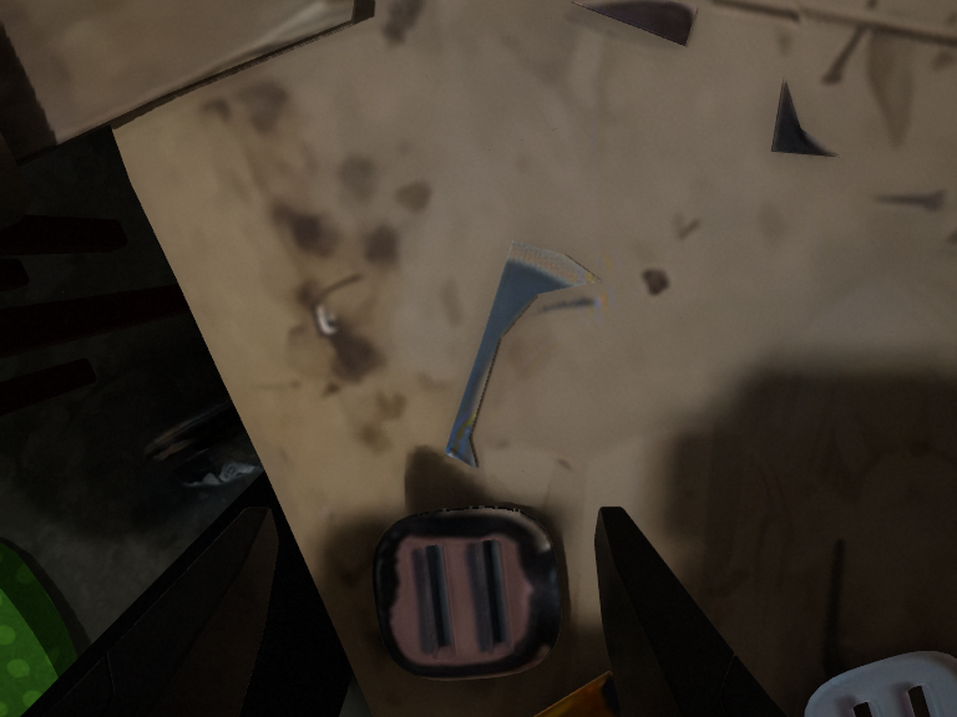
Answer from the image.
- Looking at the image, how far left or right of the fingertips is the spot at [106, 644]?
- 19.5 cm to the left
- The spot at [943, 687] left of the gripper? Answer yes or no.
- No
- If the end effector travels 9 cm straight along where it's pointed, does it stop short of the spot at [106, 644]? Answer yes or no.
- Yes
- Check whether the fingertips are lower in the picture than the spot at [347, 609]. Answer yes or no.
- No
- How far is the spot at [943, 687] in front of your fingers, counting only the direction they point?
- 0.7 cm
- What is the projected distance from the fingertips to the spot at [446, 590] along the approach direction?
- 2.0 cm
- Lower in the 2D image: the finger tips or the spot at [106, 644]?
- The spot at [106, 644]
